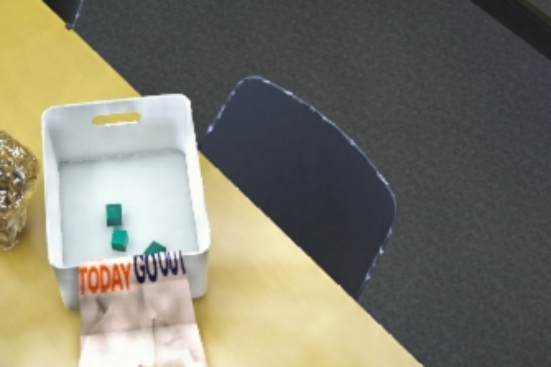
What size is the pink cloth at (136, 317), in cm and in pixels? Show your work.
True span ≈ 20.5 cm
Edges: (80, 323), (194, 311)
Span in the image = √((194 - 80)² + (323 - 311)²) = 115 px
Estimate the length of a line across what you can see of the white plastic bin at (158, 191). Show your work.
True span ≈ 29.2 cm
Edges: (46, 210), (203, 193)
Span in the image = √((203 - 46)² + (210 - 193)²) = 158 px
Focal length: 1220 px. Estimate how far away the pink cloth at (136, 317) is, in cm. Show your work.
Depth = focal length × true span / span in the image = 1220 × 20.5 / 115 = 217.5 cm
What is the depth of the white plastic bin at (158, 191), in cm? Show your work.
Depth = focal length × true span / span in the image = 1220 × 29.2 / 158 = 225.5 cm
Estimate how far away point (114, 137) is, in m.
2.454
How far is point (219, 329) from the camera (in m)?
2.239
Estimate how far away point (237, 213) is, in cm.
240.3
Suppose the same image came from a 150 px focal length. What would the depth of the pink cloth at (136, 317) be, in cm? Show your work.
Depth = focal length × true span / span in the image = 150 × 20.5 / 115 = 26.7 cm
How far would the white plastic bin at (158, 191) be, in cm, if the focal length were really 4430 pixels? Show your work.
Depth = focal length × true span / span in the image = 4430 × 29.2 / 158 = 818.7 cm
